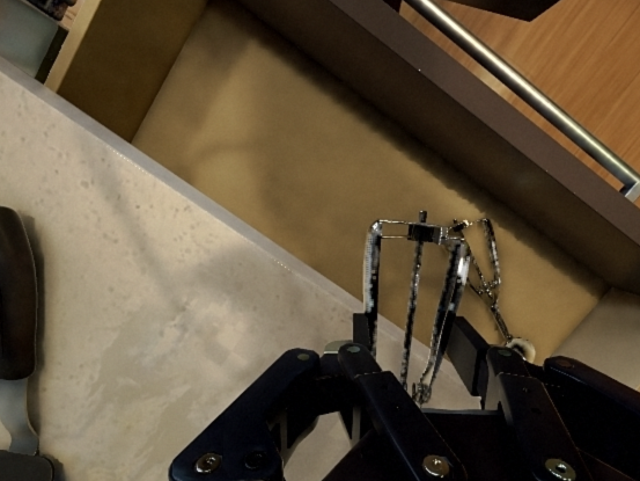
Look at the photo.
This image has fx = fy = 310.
The camera sees the silver cookie scoop near 454,292 at a depth of 14.3 cm.
Going straight from pixel 247,130 to the silver cookie scoop near 454,292 covers 33.4 cm.
In this image, the depth of pixel 264,88 is roughly 39.0 cm.
Measured from the camera, pixel 471,196 is 37.6 cm away.
